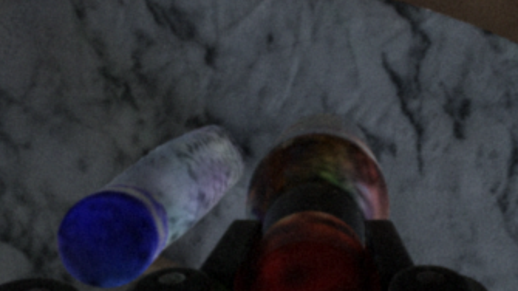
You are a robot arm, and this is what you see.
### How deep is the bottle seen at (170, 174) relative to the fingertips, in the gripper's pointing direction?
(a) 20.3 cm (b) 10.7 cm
b

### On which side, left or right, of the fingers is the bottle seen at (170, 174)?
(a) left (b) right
a

